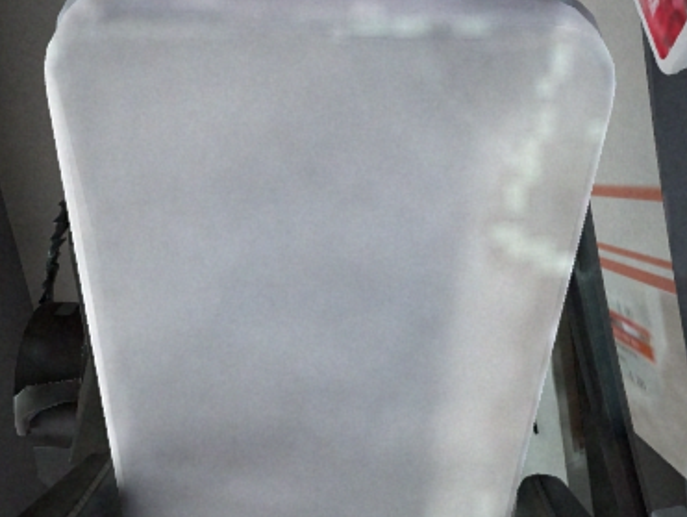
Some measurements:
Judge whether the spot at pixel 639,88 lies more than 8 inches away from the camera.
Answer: yes
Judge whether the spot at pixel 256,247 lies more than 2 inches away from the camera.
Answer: yes
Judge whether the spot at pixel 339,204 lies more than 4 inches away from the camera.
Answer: no
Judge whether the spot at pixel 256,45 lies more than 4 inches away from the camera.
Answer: no
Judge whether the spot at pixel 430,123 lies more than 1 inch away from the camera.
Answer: yes
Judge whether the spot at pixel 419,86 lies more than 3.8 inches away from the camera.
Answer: no
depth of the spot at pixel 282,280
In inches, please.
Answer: roughly 2.9 inches
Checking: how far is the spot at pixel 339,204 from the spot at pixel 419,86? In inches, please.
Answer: roughly 0.6 inches
